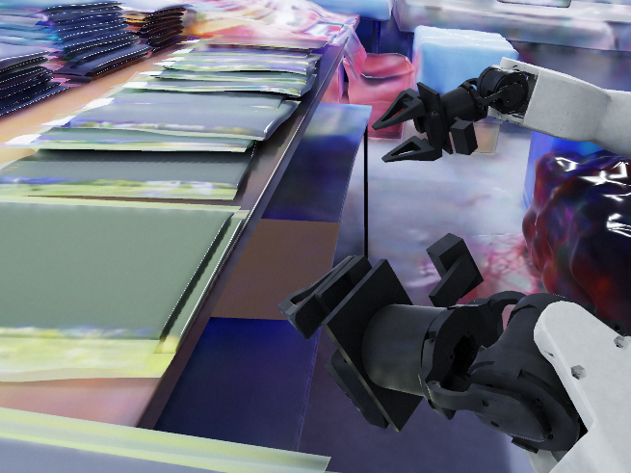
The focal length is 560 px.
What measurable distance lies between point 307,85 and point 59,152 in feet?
1.73

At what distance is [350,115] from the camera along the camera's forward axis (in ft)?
6.76

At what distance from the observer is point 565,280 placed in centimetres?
181.9

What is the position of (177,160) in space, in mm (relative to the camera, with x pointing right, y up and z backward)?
(-201, 118, -917)

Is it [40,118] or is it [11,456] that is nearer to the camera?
[11,456]

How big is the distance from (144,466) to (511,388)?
249 millimetres

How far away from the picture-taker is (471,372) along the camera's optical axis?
0.29 meters

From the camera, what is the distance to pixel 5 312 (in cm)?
57.7

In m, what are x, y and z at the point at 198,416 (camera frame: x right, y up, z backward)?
(-0.154, -0.250, -0.840)

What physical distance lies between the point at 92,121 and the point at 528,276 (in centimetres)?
171.6

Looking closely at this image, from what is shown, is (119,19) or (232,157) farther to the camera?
(119,19)

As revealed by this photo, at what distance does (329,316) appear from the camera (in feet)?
1.19

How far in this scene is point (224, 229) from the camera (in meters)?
0.72

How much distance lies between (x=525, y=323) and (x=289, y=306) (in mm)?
192

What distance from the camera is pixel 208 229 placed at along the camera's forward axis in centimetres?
70.4

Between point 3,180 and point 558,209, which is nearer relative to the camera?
point 3,180

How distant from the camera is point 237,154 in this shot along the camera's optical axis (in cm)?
95.3
